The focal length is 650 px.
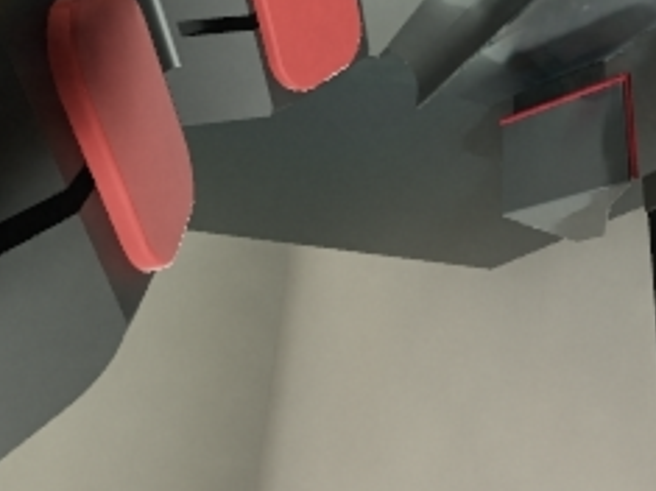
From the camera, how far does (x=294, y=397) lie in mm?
1797

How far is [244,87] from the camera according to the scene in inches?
5.29

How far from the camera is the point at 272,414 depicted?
1988mm

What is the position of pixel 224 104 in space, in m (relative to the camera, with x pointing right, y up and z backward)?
(-0.018, 0.028, -0.137)

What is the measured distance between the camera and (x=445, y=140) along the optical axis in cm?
49.3

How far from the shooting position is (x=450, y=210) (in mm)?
652

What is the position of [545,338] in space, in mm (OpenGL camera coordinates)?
(255, -110, -750)

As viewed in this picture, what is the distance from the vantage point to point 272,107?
0.447ft

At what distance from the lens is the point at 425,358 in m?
1.072

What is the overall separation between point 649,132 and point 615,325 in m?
0.261

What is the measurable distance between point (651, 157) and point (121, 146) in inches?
19.13

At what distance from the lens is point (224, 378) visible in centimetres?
206.2

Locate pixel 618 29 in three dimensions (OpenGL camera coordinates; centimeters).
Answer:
(15.7, 11.9, -32.1)

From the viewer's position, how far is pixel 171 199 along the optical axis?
9.8 cm
